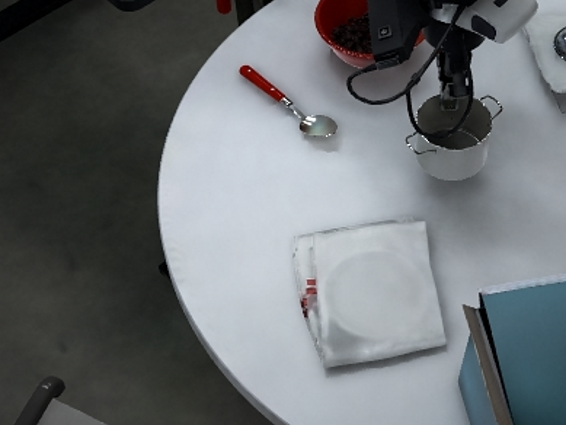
the red handled spoon at <317, 124> depth value - 1.4 m.
est. distance the steel small pot at <470, 149> to the white towel at <383, 291> - 0.2 m.
depth reading for point <297, 348> - 1.2 m.
point <140, 322>-the steel small pot at <470, 149> closer to camera - The steel small pot at <470, 149>.
Euclidean point <408, 44>–the red handled spoon at <317, 124> - 0.3 m.
the white towel at <383, 291> depth estimate - 1.3 m.
point <122, 390> minus point <473, 252> depth - 0.8 m.
